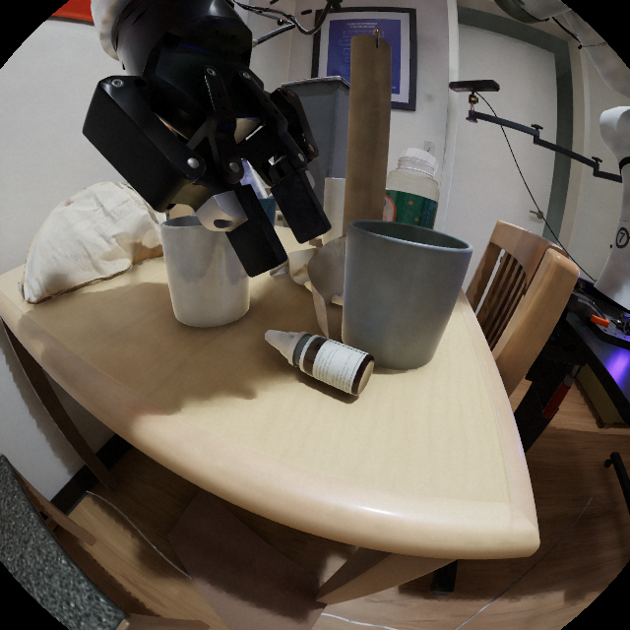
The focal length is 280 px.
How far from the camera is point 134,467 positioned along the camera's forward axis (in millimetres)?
754

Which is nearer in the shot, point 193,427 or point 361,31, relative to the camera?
point 193,427

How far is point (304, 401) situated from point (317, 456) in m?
0.038

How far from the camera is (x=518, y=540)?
0.071 m

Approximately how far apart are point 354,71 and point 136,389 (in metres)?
0.336

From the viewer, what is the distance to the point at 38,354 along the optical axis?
158 millimetres

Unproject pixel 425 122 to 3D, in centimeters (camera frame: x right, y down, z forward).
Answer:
(63.2, -109.8, 121.5)

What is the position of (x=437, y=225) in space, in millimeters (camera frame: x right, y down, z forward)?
(721, -524, 1453)

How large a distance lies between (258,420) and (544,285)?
9.03 inches

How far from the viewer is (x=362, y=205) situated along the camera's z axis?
26.0cm

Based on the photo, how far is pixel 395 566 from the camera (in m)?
0.133

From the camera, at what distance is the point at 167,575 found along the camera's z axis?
1.469 ft

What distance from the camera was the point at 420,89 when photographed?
1.124m

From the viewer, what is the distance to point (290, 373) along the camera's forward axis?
17.3cm

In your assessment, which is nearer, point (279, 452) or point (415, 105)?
point (279, 452)

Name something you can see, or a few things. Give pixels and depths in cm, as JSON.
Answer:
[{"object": "cream cloth bag", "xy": [104, 237], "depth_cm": 29.5}, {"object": "grey mug", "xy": [399, 321], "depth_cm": 16.1}, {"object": "brown cardboard tube", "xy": [360, 173], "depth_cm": 24.6}, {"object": "chair", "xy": [549, 279], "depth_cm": 16.1}]

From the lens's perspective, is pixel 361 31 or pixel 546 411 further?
pixel 361 31

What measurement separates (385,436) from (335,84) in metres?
0.611
